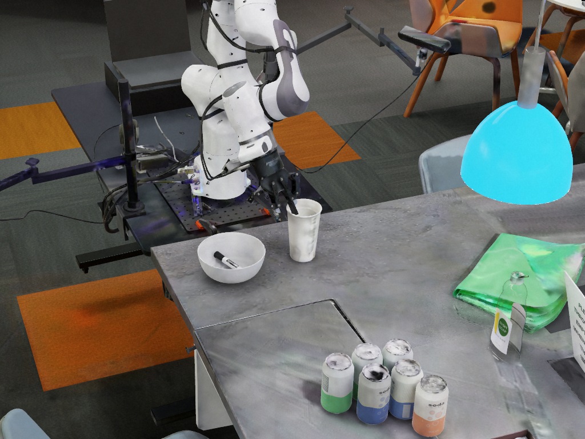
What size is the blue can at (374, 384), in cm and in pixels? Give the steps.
Real size: about 12.8 cm
Opposite edges: (371, 424), (376, 363)
Size in pixels = sqrt((376 - 371)^2 + (424 - 363)^2) = 61 px
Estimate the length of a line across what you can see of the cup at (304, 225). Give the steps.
Real size: about 16.5 cm
Opposite edges: (304, 198), (304, 262)
Size in pixels = 262 - 198 = 64 px
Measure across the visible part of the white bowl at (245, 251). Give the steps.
Real size: about 16.4 cm
Opposite edges: (198, 257), (264, 257)
Size in pixels = 264 - 198 = 66 px
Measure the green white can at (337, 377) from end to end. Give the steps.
Real size: about 12.8 cm
Opposite edges: (335, 413), (339, 352)
Size in pixels = sqrt((339 - 335)^2 + (413 - 352)^2) = 61 px
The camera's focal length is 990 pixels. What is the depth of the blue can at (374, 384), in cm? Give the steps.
Distance from the camera = focal length * real size / size in pixels = 990 * 12.8 / 61 = 207.7 cm
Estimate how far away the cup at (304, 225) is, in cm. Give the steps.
Distance from the camera = focal length * real size / size in pixels = 990 * 16.5 / 64 = 255.2 cm
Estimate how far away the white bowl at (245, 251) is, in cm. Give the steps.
Distance from the camera = focal length * real size / size in pixels = 990 * 16.4 / 66 = 246.0 cm
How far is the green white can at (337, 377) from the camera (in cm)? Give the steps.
Distance from the camera = focal length * real size / size in pixels = 990 * 12.8 / 61 = 207.7 cm
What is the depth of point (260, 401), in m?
2.111
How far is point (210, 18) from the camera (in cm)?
277.2
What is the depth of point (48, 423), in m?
3.422
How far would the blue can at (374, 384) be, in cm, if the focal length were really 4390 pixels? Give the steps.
Distance from the camera = focal length * real size / size in pixels = 4390 * 12.8 / 61 = 921.2 cm
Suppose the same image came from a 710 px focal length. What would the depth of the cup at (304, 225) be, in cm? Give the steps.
Distance from the camera = focal length * real size / size in pixels = 710 * 16.5 / 64 = 183.0 cm
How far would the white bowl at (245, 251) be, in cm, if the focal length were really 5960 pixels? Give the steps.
Distance from the camera = focal length * real size / size in pixels = 5960 * 16.4 / 66 = 1481.0 cm
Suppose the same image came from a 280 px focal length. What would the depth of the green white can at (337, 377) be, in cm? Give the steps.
Distance from the camera = focal length * real size / size in pixels = 280 * 12.8 / 61 = 58.8 cm
